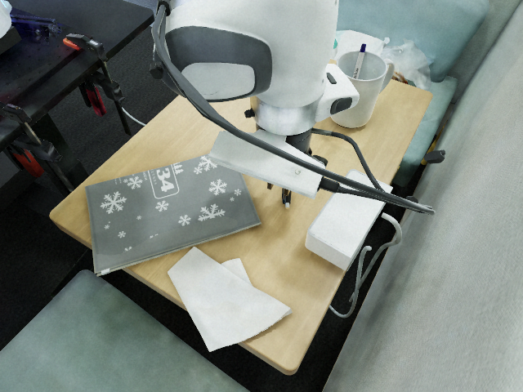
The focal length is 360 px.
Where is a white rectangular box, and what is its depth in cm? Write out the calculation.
Pixel: (343, 212)
Edges: (320, 212), (366, 237)
Apparent size = √((366 - 320)² + (237 - 212)²) = 52 px
Actual size ≈ 7.4 cm
Depth = focal length × actual size / apparent size = 360 × 7.4 / 52 = 51.2 cm
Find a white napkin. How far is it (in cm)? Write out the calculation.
Pixel: (223, 308)
Edges: (212, 258), (253, 336)
Apparent size = √((253 - 212)² + (336 - 258)²) = 88 px
Actual size ≈ 13.2 cm
Depth = focal length × actual size / apparent size = 360 × 13.2 / 88 = 54.0 cm
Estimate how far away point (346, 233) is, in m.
0.50
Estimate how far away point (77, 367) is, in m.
0.77
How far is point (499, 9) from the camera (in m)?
1.10
